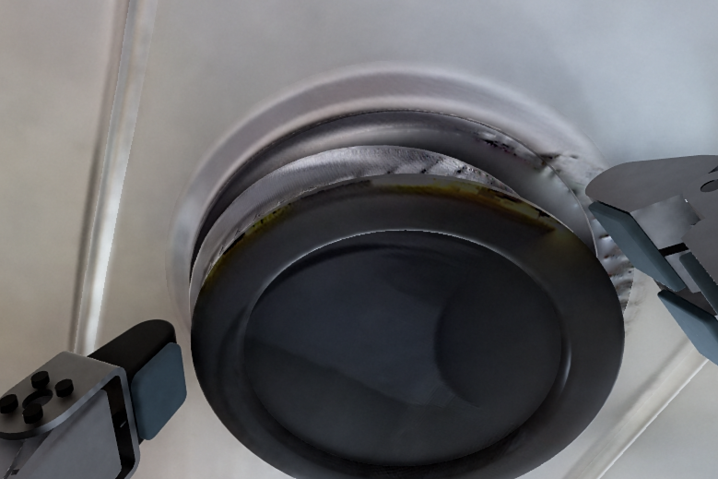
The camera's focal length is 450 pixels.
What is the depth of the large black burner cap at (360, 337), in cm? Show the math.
True size ~ 12.7 cm
Endpoints: (190, 337), (624, 337)
Size in the image = 624 - 190 = 434 px
Depth = focal length * true size / size in the image = 450 * 12.7 / 434 = 13.2 cm
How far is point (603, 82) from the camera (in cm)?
13.6
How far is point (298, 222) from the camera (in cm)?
11.8
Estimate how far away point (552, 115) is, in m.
0.141
